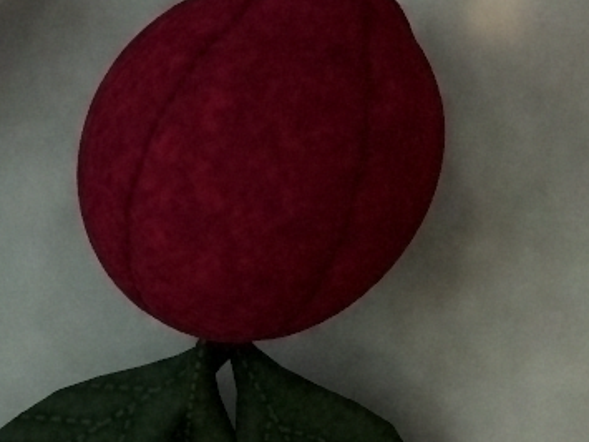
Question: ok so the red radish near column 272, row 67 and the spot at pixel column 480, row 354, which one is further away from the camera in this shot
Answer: The spot at pixel column 480, row 354.

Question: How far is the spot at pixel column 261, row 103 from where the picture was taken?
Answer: 11.7 centimeters.

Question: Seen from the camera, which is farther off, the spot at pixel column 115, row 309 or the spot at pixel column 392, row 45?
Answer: The spot at pixel column 115, row 309.

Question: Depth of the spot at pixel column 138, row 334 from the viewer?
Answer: 20.8 centimeters.

